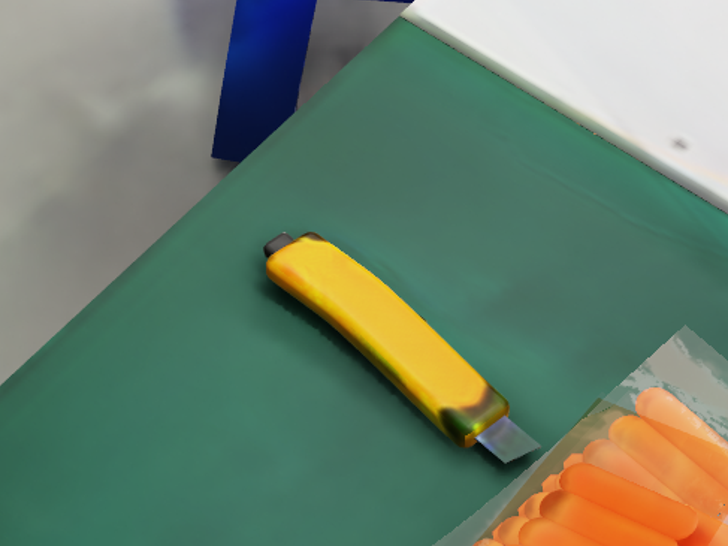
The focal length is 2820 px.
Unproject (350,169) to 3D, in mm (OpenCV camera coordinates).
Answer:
(-6, -47, 1293)

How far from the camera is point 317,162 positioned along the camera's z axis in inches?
51.00

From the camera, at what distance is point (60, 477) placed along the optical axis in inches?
46.89

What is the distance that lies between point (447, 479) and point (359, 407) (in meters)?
0.052

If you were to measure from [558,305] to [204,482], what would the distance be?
180 millimetres

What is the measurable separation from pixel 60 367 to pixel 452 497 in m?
0.181

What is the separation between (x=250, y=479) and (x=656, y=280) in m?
0.207

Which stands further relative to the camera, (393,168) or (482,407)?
(393,168)

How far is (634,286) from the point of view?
49.42 inches

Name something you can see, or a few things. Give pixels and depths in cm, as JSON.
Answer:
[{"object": "yellow utility knife", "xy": [413, 350], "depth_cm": 121.4}]

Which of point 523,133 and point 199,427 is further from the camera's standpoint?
point 523,133

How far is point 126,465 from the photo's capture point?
1195mm

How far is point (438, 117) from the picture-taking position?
1312mm

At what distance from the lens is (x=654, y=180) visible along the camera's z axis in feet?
4.237

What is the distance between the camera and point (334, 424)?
3.967 ft

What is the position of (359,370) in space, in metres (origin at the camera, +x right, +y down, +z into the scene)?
(-0.002, 0.042, 1.226)

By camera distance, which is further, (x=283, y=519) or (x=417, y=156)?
(x=417, y=156)

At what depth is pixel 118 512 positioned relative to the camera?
1.181m
